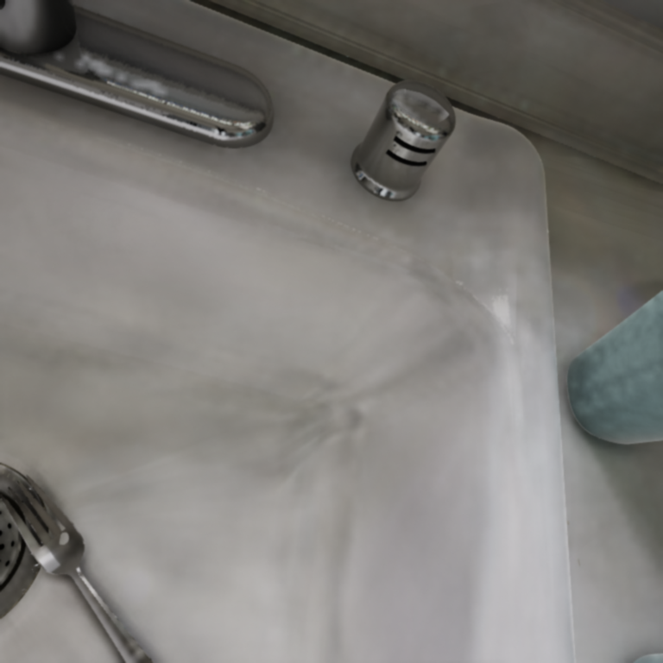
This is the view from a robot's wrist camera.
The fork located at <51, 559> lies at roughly 35cm from the camera.
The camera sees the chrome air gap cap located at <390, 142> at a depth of 28cm.
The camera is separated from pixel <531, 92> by 39cm.
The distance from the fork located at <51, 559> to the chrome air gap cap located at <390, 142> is 34cm.
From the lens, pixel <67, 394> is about 38cm away.
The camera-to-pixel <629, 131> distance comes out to 40cm.
